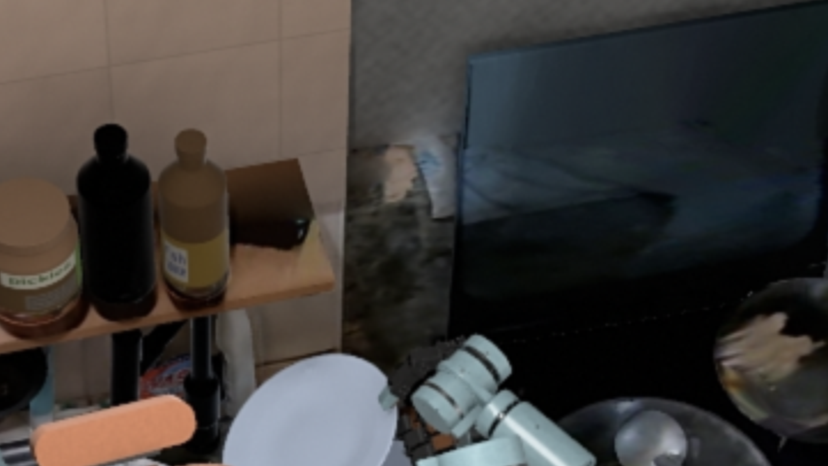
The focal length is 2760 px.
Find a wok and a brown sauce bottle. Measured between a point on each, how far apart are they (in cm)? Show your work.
Wok: pixel (792, 356), depth: about 366.3 cm
Brown sauce bottle: pixel (205, 262), depth: about 315.6 cm
Offset in the image plane: about 76.3 cm
Depth offset = 366.3 - 315.6 = 50.7 cm
Distance = sqrt(offset in the image plane^2 + depth offset^2) = sqrt(76.3^2 + 50.7^2) = 91.6 cm
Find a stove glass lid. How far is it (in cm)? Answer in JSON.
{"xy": [730, 152], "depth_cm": 351.7}
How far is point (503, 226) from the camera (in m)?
3.530
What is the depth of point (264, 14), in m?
3.145
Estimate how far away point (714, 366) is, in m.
3.711
